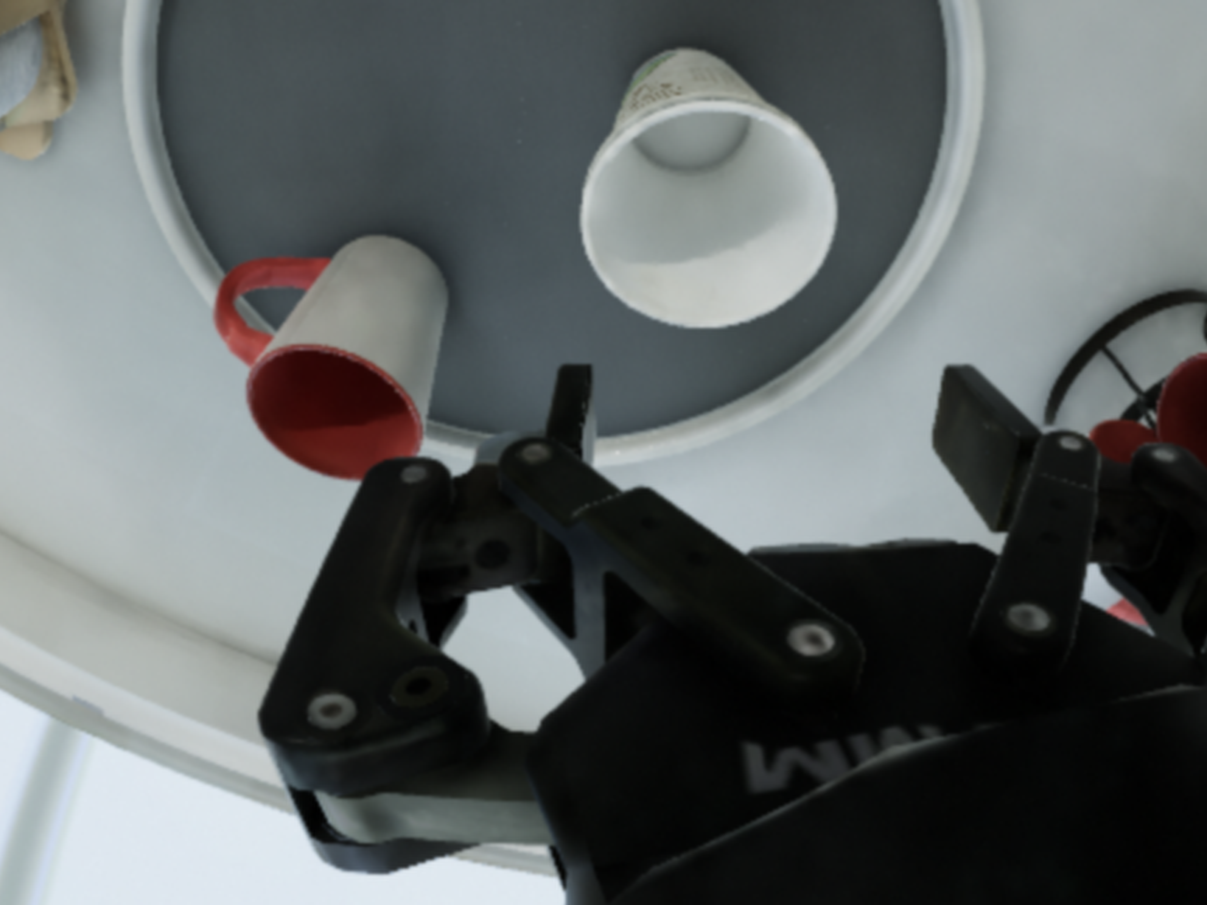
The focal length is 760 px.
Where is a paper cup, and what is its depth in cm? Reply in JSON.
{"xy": [751, 205], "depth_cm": 32.1}
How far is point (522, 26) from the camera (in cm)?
32.8
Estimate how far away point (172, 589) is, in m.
0.68
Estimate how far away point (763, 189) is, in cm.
31.9
